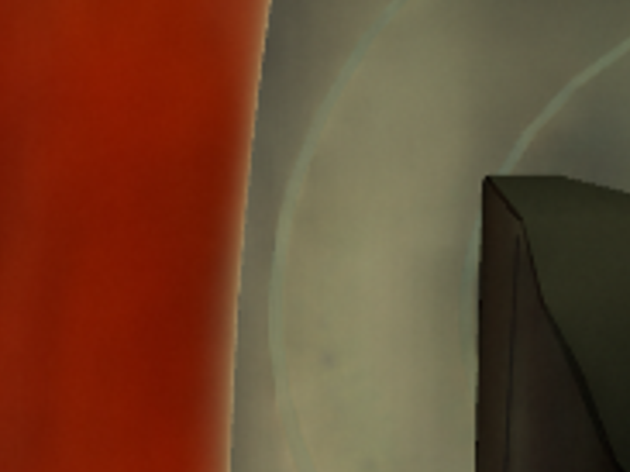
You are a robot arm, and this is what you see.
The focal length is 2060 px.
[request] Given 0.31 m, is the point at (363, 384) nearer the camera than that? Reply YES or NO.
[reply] YES
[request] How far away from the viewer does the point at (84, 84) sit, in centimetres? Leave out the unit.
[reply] 9.8
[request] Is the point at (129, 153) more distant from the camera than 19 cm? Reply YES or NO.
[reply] NO
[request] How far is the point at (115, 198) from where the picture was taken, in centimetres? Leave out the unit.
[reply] 10.0
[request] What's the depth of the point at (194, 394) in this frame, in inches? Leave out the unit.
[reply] 4.3
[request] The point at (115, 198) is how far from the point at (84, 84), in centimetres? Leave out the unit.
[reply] 0.6
